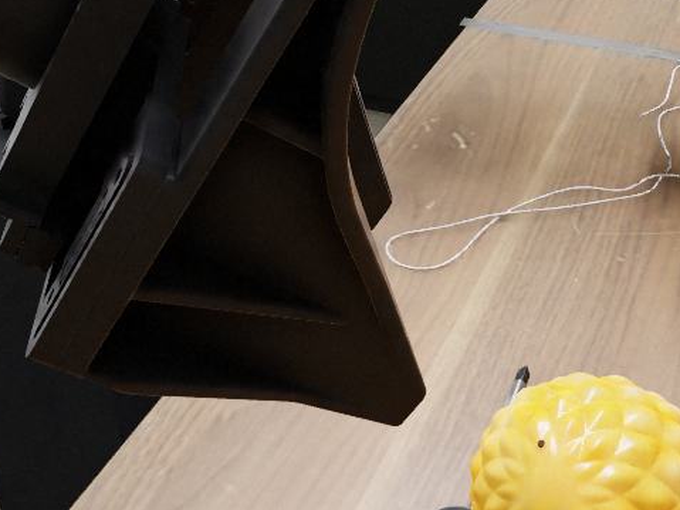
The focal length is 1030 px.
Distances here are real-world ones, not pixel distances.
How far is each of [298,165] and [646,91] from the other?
1.978ft

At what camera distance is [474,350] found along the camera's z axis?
50.6cm

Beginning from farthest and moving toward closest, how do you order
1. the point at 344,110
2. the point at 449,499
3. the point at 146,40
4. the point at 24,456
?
the point at 24,456
the point at 449,499
the point at 146,40
the point at 344,110

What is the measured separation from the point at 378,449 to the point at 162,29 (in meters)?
0.298

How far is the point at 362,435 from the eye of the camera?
45.9 centimetres

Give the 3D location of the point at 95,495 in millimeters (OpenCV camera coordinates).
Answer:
(-102, 100, 432)

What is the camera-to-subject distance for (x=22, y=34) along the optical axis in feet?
0.609

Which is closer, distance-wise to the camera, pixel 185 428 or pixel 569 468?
pixel 569 468

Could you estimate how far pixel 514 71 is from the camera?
30.06 inches

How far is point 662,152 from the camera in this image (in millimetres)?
664

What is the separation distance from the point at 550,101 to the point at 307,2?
0.599 m

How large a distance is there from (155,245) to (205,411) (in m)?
0.310

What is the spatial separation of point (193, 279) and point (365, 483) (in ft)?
0.868

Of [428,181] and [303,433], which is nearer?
[303,433]

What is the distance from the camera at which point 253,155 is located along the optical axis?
18.3 centimetres

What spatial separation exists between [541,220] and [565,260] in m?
0.040

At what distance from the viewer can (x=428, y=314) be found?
0.529 metres

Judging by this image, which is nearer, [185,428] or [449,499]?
[449,499]

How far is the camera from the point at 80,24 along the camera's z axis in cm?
17.5

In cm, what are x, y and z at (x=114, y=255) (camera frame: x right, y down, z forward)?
(-3.8, 0.0, 17.3)

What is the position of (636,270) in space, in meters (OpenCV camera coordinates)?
(0.161, 0.008, 0.559)

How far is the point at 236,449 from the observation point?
452mm

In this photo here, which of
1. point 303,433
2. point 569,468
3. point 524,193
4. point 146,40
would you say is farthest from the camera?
point 524,193
